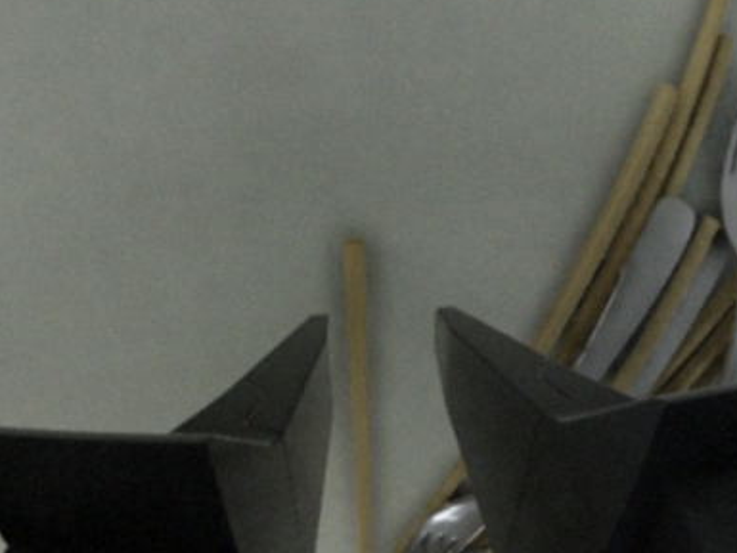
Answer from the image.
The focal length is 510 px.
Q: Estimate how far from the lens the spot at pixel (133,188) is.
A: 135 mm
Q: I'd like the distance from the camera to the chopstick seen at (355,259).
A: 139 mm
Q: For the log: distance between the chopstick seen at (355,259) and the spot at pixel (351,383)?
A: 41 mm
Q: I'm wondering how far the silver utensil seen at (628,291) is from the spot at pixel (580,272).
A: 17 mm
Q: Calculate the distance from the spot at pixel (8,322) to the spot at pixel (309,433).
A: 139 mm
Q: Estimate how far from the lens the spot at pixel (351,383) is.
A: 155 mm
